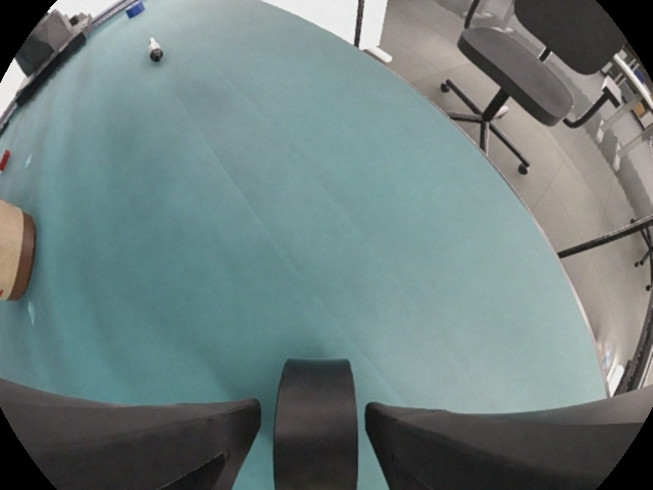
[request] How far off is pixel 360,174 from whoever took this picture?
[reply] 0.110m.
[request] Which object, pixel 313,355 or the gauge at pixel 314,434, has more distance to the camera?
[reply] Pixel 313,355.
[request] Based on this photo, what's the distance between the gauge at pixel 314,434 and pixel 313,355?
[reply] 0.048m.
[request] What's the camera depth reading for pixel 559,339?
[reply] 0.090m.
